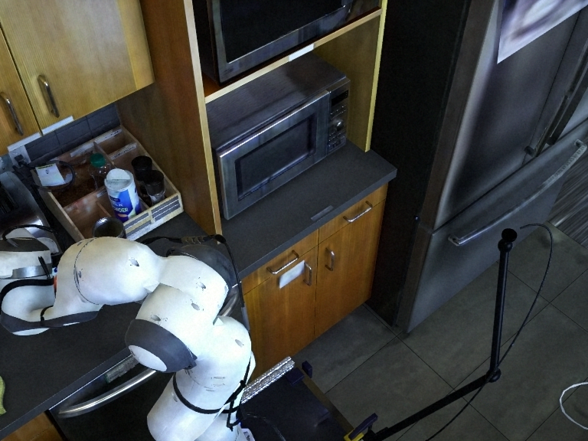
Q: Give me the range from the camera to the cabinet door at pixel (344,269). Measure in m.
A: 2.37
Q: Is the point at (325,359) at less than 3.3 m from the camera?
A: Yes
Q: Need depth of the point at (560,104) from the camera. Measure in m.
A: 2.02
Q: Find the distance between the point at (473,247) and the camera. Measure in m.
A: 2.55
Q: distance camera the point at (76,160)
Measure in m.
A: 1.99
